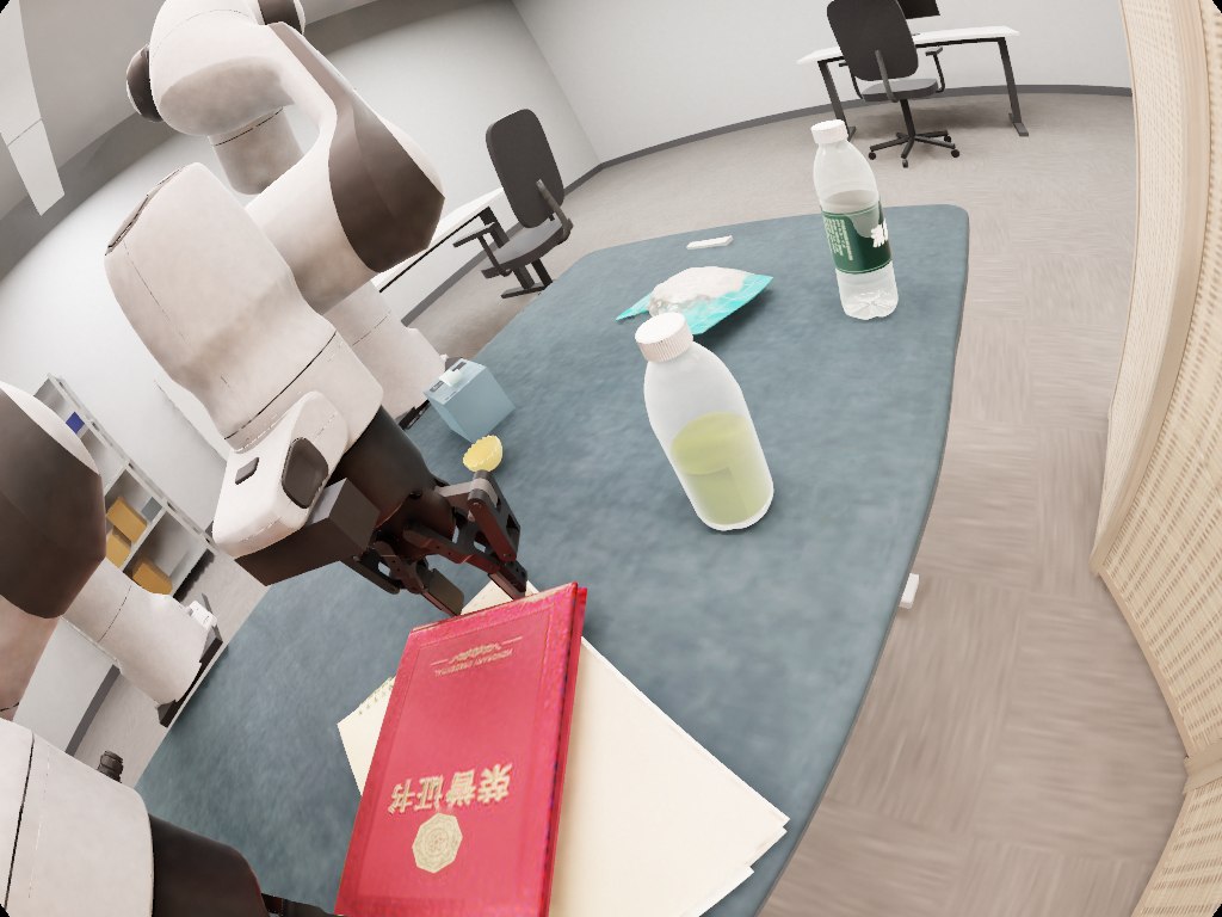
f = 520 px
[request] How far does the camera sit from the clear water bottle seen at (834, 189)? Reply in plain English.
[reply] Approximately 37.5 centimetres.
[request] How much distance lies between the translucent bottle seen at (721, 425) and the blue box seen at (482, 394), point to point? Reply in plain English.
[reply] ~38.3 centimetres
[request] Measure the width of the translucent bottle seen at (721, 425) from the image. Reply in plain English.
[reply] Approximately 5.8 centimetres.
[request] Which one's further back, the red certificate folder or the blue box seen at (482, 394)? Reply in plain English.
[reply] The blue box is further away.
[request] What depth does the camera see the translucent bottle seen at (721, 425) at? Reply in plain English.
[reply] The depth is 29.9 centimetres.
